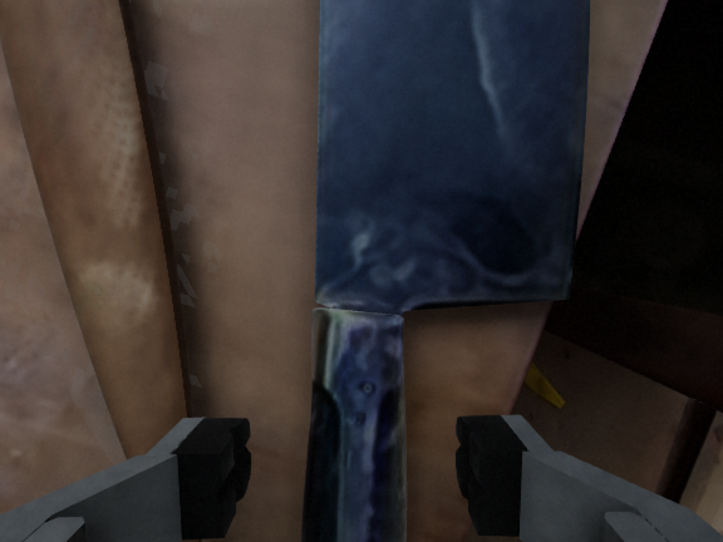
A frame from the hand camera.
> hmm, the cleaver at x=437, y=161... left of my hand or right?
right
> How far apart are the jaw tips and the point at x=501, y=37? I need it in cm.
11.7
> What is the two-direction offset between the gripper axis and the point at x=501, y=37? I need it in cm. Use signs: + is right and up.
4.1, 10.7
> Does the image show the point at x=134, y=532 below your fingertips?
yes
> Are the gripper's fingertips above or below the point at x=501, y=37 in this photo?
below
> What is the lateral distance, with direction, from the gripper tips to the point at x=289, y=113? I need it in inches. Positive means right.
-0.8
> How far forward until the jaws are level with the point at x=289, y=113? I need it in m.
0.025
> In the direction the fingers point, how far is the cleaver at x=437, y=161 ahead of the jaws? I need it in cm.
2.0
